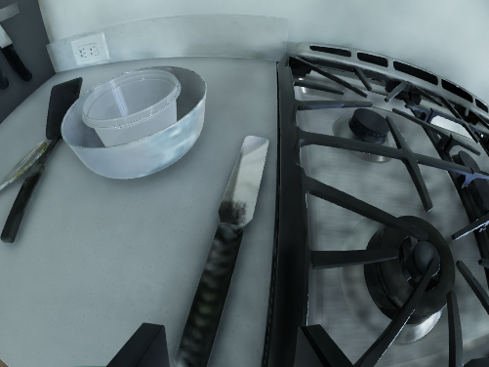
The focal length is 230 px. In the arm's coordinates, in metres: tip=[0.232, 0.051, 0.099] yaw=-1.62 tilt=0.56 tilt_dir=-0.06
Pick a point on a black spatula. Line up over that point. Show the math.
Black spatula: pixel (61, 104)
Where the gripper would land: (232, 346)
Offset right in the picture ≈ -0.292 m
Offset up in the picture ≈ 0.297 m
Picture right, in the arm's axes = (cos(yaw), sin(yaw)) = (cos(-1.62), sin(-1.62)) = (-0.049, -0.999)
Picture up, in the arm's axes = (-sin(yaw), cos(yaw)) = (0.999, -0.049)
Move = offset right × picture right + offset up × picture up = -0.292 × (-0.049, -0.999) + 0.297 × (0.999, -0.049) = (0.311, 0.277) m
Target = tip + move = (0.232, 0.051) + (0.311, 0.277) = (0.543, 0.328) m
Distance to move = √(0.311² + 0.277²) = 0.416 m
Already lined up (within 0.02 m)? 0.416 ≥ 0.02, so no
